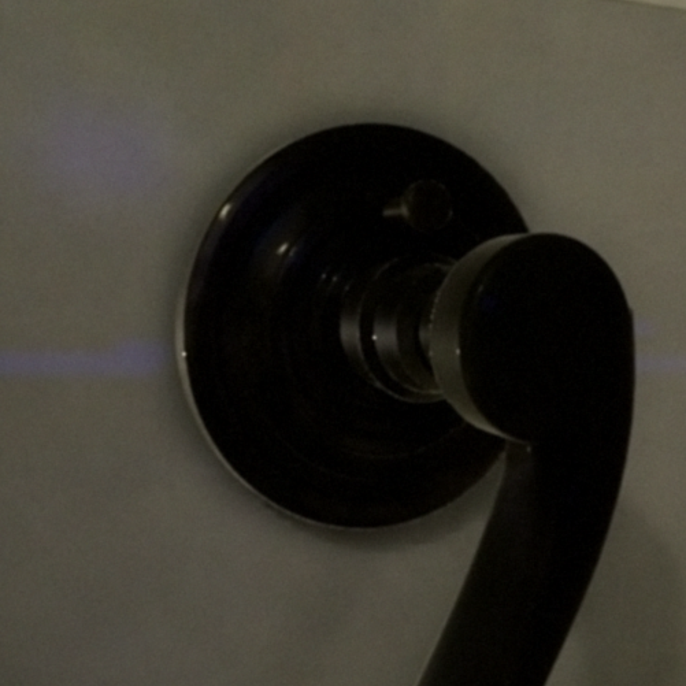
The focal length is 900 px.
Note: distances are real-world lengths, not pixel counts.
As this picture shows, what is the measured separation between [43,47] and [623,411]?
0.10m

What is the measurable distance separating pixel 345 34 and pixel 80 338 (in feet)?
0.21

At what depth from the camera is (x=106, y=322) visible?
13.8cm

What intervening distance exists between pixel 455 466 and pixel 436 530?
14 mm

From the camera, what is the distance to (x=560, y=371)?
0.10 metres

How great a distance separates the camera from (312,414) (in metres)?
0.14

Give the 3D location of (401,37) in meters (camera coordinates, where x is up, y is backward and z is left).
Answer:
(0.053, -0.151, -0.010)

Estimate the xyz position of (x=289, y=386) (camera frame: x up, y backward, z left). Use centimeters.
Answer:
(-0.6, -14.0, 0.8)

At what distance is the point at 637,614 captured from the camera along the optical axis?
0.587 feet

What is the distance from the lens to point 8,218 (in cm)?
13.2

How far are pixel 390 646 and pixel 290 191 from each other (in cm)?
7.8

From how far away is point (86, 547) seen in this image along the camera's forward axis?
14.0cm

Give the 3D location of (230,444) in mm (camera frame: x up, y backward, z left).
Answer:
(-14, -140, 16)

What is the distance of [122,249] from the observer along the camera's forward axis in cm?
13.8

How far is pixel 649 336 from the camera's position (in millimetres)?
176

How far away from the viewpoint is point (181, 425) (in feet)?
0.47
